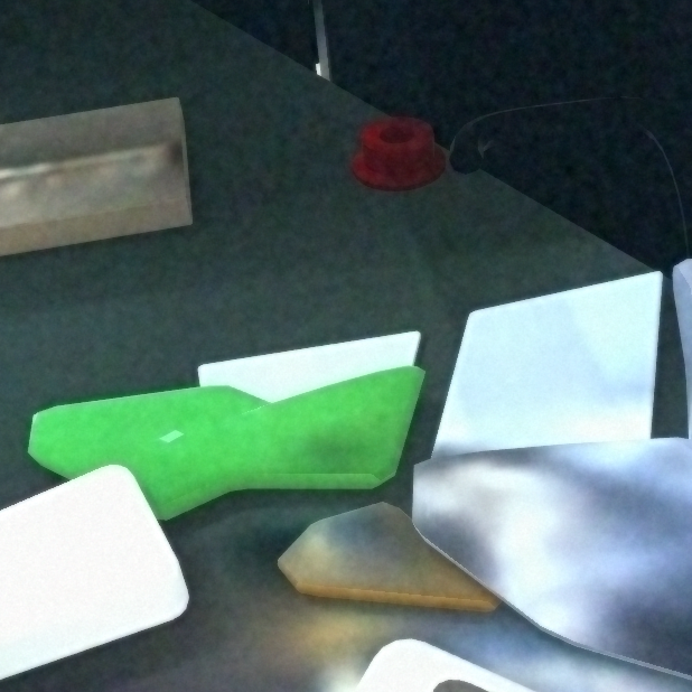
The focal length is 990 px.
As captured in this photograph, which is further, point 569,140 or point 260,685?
point 569,140

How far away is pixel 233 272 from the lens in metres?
0.321

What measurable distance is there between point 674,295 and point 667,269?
0.100 metres

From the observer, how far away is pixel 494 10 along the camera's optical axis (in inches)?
25.15

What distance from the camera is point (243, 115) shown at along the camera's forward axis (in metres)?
0.402

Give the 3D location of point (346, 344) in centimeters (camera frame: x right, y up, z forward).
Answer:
(0.0, 0.0, 28.6)

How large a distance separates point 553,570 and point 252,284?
14.5 cm

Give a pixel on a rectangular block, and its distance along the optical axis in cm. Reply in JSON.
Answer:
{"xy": [76, 196], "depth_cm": 34.2}

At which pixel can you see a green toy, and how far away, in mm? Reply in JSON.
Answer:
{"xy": [340, 426], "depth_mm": 248}

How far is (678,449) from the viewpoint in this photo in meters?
0.231

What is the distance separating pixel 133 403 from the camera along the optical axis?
26.0 cm

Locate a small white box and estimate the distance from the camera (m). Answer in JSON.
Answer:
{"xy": [94, 525], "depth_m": 0.225}

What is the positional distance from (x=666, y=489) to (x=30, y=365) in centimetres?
18.3

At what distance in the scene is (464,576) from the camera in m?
0.218

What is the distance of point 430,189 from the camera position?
348 mm

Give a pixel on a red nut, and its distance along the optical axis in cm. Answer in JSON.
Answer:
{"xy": [405, 143], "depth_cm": 34.8}

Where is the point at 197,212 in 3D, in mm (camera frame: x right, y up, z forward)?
(-53, 47, 350)

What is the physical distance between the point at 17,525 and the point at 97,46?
306 mm

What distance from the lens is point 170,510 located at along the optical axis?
0.241m

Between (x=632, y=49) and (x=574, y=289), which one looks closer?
(x=574, y=289)
